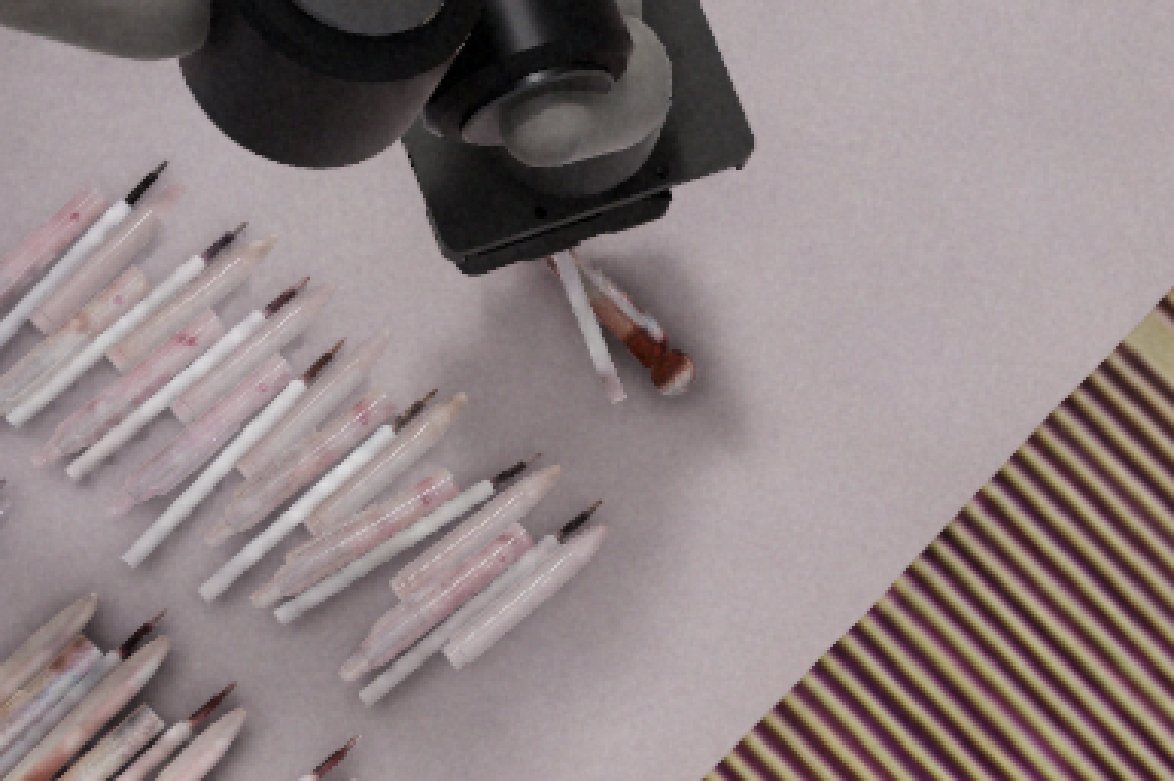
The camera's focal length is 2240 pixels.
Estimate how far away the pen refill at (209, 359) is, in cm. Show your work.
Real span ≈ 11.0 cm
Opposite edges: (69, 477), (309, 276)
Span in pixels = √((309 − 69)² + (477 − 276)²) = 313 px
Distance from the camera = focal length × real span / span in pixels = 2240 × 11.0 / 313 = 78.7 cm
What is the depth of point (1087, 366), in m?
0.829
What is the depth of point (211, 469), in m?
0.782
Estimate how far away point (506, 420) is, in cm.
80.5
